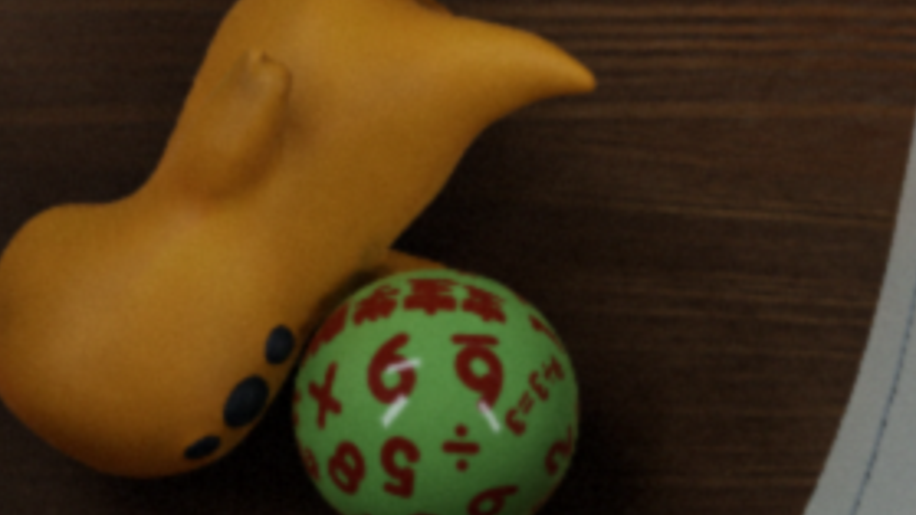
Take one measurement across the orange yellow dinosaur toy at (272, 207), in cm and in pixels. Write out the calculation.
Real span: about 13.1 cm
Opposite edges: (49, 443), (453, 16)
Span in the image = sqrt((453 - 49)^2 + (443 - 16)^2) = 588 px
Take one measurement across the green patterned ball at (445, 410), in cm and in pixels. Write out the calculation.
Real span: about 6.5 cm
Opposite edges: (292, 410), (577, 410)
Span in the image = 577 - 292 = 285 px
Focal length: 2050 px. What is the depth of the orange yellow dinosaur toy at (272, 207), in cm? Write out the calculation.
Distance = focal length * real span / span in the image = 2050 * 13.1 / 588 = 45.7 cm
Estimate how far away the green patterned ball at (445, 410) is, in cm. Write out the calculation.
Distance = focal length * real span / span in the image = 2050 * 6.5 / 285 = 46.8 cm
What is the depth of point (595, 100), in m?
0.521
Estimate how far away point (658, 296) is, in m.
0.523
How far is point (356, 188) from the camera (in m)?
0.465
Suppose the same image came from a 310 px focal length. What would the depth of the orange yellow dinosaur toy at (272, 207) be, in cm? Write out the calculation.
Distance = focal length * real span / span in the image = 310 * 13.1 / 588 = 6.9 cm
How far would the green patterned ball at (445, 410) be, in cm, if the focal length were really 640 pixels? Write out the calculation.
Distance = focal length * real span / span in the image = 640 * 6.5 / 285 = 14.6 cm
